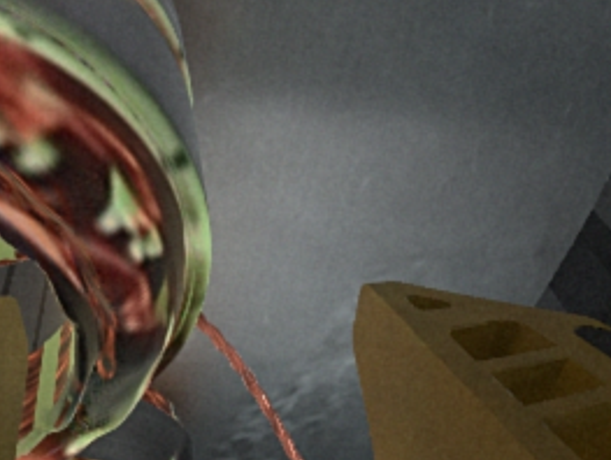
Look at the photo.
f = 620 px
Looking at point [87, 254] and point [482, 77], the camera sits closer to point [87, 254].
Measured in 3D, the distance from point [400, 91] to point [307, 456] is 219 mm.
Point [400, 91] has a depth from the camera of 213 mm.
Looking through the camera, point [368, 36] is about 198 mm away.
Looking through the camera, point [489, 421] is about 60 mm away.
